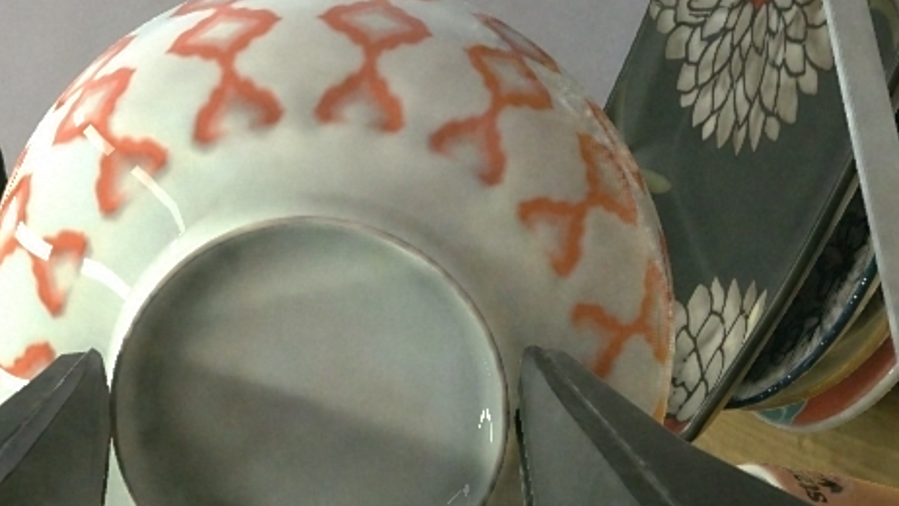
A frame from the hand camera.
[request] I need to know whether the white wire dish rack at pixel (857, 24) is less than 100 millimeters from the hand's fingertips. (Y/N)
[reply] N
